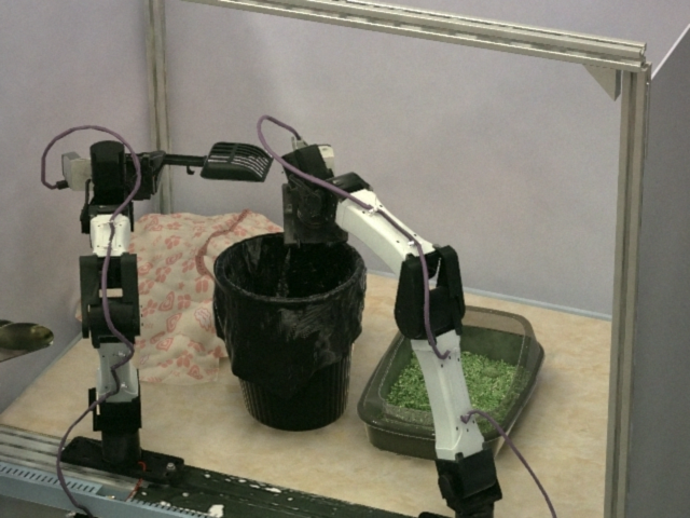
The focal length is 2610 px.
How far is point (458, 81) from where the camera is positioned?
4.606 meters

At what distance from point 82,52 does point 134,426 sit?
0.739 m

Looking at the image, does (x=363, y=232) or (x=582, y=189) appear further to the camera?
(x=582, y=189)

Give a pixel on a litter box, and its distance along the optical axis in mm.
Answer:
(510, 338), 4509 mm

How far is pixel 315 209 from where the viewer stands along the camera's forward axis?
13.312 feet

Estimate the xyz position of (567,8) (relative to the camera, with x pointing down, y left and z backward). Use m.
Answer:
(-0.429, -0.381, -4.457)

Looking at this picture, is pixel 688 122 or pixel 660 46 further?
pixel 660 46

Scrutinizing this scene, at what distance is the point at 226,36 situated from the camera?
15.576ft

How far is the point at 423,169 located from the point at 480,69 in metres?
0.242

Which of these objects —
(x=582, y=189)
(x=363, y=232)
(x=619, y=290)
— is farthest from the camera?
(x=582, y=189)

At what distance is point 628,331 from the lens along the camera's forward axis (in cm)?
343.9

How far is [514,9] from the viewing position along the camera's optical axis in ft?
14.753

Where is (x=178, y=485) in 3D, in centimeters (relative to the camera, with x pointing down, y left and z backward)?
(36.6, 27.0, -421.8)

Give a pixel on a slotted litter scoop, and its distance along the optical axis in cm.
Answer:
[256, 152], 441.2 cm

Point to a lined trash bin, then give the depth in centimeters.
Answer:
[287,331], 421.5 centimeters

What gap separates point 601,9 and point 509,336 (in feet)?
1.913

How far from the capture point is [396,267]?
3952mm

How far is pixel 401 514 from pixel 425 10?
3.507 ft

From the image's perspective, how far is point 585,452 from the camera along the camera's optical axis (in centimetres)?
429.4

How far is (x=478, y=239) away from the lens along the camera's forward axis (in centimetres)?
474.5
